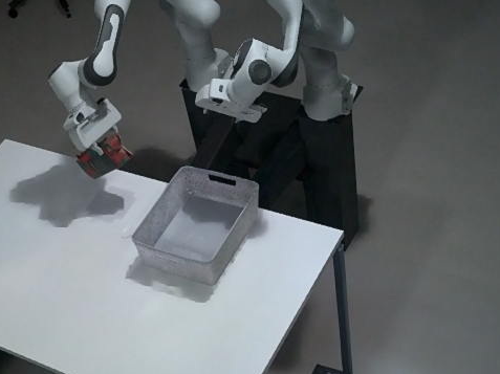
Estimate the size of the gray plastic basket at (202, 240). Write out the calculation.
Real size: about 36.8 cm
Edges: (166, 272), (227, 174)
Size in the image = sqrt((227 - 166)^2 + (272 - 174)^2) = 115 px
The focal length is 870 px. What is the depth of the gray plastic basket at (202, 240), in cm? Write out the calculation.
Depth = focal length * real size / size in the image = 870 * 36.8 / 115 = 278.4 cm
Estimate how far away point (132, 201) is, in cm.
290.8
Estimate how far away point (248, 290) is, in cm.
256.6
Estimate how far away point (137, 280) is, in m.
2.678
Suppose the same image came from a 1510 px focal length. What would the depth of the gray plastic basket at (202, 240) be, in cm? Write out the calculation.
Depth = focal length * real size / size in the image = 1510 * 36.8 / 115 = 483.2 cm
